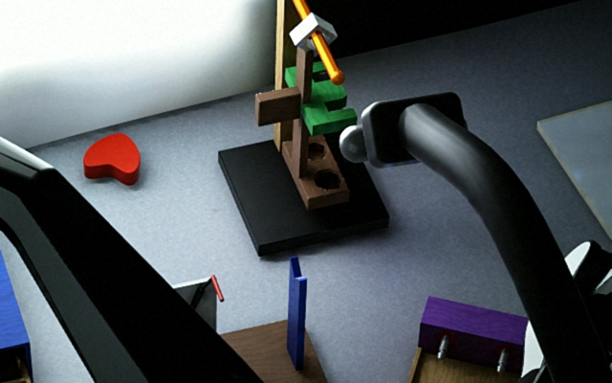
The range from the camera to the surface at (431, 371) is 2.12 m.
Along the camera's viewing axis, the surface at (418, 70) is 2.40 m out.
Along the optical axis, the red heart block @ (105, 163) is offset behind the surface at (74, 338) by 0.74 m.
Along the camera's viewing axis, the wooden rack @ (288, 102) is 2.16 m out.
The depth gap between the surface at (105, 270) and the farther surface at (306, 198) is 0.67 m.
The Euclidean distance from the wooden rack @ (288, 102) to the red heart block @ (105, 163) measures 0.22 m.
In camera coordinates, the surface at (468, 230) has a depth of 2.26 m.
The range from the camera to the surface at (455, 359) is 2.13 m.
